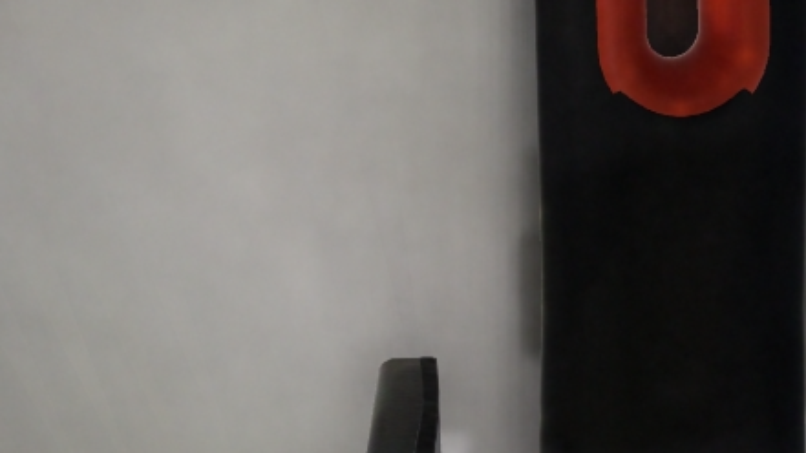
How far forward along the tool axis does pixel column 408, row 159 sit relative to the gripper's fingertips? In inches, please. 0.9 inches.
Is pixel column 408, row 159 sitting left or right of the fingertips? Left.
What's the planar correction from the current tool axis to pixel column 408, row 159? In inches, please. Left 1.5 inches, up 1.0 inches.
